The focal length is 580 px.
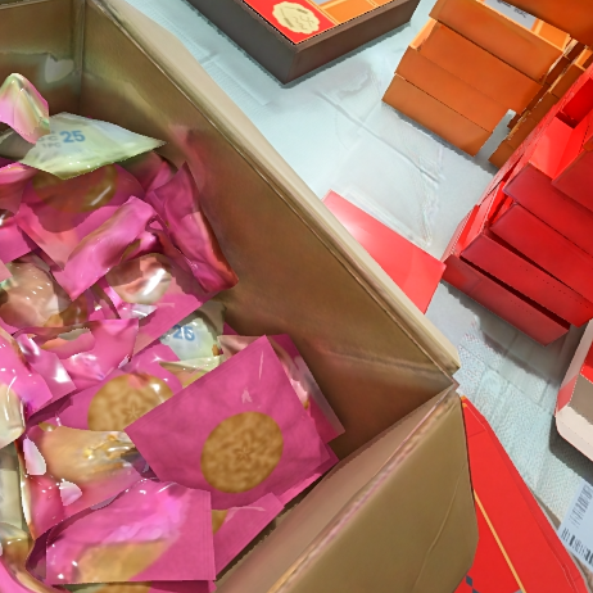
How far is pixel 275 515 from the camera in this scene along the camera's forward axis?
45.6 centimetres

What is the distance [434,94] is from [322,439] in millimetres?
512

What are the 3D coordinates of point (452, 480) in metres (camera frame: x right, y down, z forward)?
(0.099, 0.116, 0.368)

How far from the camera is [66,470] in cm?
40.1

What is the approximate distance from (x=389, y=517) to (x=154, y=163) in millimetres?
320

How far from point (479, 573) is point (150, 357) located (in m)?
0.330

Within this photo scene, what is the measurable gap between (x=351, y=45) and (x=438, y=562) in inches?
27.73

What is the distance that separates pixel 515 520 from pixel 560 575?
0.187 ft

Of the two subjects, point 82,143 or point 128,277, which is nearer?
point 82,143

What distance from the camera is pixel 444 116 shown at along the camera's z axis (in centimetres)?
78.0

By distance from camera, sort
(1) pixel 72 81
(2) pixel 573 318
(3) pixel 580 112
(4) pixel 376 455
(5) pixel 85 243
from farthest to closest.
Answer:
(2) pixel 573 318 → (3) pixel 580 112 → (1) pixel 72 81 → (5) pixel 85 243 → (4) pixel 376 455

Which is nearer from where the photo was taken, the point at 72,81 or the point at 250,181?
the point at 250,181

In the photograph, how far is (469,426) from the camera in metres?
0.567

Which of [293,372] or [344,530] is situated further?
[293,372]

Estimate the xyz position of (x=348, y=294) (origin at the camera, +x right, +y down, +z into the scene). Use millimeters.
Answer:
(36, -1, 399)

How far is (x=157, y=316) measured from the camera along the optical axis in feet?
1.545

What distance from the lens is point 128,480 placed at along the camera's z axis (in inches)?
16.26

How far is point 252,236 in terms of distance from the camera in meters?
0.447

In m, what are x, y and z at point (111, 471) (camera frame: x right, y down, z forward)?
(-0.128, 0.121, 0.408)

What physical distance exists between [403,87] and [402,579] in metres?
0.631

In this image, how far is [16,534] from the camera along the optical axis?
1.249 feet

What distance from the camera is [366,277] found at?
382 millimetres

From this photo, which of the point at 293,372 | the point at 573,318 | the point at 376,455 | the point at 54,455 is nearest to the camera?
the point at 376,455
